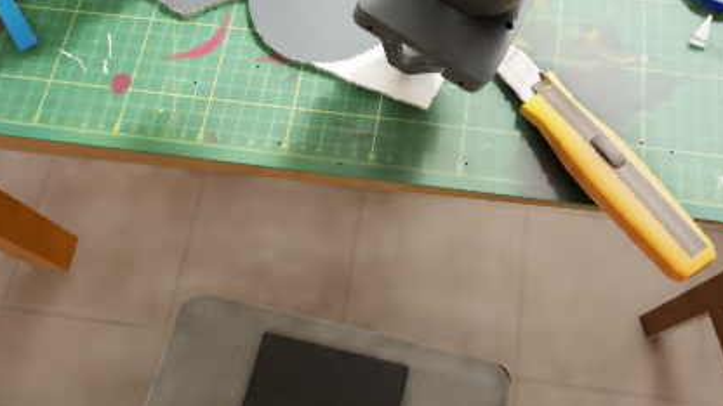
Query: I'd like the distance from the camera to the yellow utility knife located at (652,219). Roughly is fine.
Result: 32 cm
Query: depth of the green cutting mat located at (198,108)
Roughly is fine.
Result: 38 cm
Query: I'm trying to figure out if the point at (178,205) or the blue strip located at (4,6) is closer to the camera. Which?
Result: The blue strip located at (4,6)
